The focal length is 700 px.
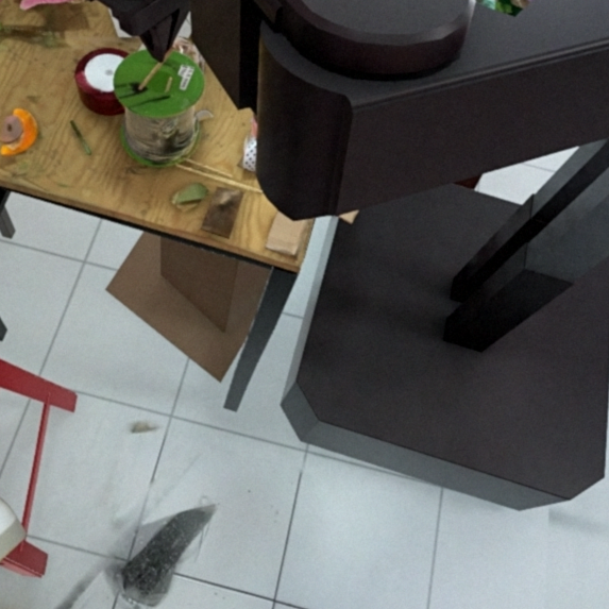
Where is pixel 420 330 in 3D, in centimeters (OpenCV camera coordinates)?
(23.0, 4.9, 143.6)

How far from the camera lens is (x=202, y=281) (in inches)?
57.41

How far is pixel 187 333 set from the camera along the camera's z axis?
1600 mm

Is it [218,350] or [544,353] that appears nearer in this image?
[544,353]

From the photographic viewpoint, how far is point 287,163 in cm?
32.3

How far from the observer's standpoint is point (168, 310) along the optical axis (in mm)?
1611

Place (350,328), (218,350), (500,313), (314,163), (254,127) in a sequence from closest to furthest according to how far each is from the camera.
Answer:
(314,163) < (254,127) < (500,313) < (350,328) < (218,350)

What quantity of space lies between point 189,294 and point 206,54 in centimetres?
120.8

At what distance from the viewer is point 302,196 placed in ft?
1.090

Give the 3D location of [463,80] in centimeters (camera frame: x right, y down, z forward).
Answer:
(6.6, -9.4, 29.2)

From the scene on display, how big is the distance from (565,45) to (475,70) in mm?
47

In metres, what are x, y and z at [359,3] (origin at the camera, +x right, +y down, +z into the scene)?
(0.023, -0.124, 0.282)

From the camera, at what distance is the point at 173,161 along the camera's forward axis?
0.842 m

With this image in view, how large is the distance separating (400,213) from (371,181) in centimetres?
123.4

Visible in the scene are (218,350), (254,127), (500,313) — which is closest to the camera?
(254,127)

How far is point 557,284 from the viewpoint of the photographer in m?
1.133

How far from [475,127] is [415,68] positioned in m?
0.050

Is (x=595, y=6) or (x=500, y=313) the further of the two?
(x=500, y=313)

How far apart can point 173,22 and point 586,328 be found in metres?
1.179

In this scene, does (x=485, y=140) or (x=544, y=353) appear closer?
(x=485, y=140)

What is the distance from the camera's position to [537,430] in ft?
4.604

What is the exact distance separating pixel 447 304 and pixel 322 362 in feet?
0.978

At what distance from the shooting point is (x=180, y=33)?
91.1cm
